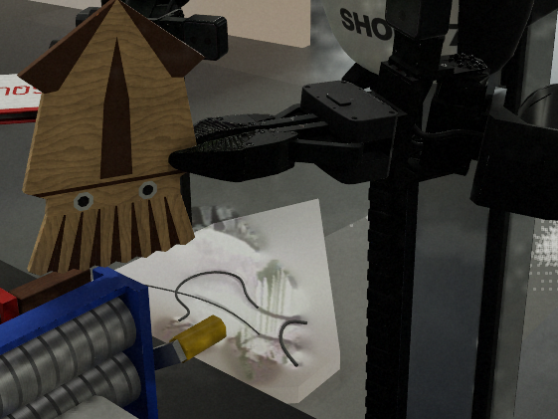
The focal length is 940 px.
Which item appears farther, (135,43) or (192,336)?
(192,336)

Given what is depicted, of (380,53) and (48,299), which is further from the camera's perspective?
(380,53)

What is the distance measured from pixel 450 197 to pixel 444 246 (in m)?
0.071

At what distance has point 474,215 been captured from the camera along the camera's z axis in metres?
1.184

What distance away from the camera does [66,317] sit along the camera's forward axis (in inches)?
25.43

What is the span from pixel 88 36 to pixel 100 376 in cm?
25.0

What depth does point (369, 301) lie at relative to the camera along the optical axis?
136.7 centimetres

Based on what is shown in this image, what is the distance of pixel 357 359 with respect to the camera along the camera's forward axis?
8.396 feet

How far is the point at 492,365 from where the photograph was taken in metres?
1.261

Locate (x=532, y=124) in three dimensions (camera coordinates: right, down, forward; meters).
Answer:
(0.194, -0.065, 0.714)

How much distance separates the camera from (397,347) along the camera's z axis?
1.397 metres

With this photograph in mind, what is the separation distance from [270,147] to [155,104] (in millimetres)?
90

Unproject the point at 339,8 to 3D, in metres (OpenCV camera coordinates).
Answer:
(0.066, -0.217, 1.010)

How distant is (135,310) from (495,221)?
61.8cm

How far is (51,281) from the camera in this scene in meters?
0.914

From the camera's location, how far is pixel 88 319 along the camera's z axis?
0.665 m

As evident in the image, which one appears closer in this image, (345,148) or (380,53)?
(345,148)

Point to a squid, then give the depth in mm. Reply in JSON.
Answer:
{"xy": [110, 179], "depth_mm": 654}
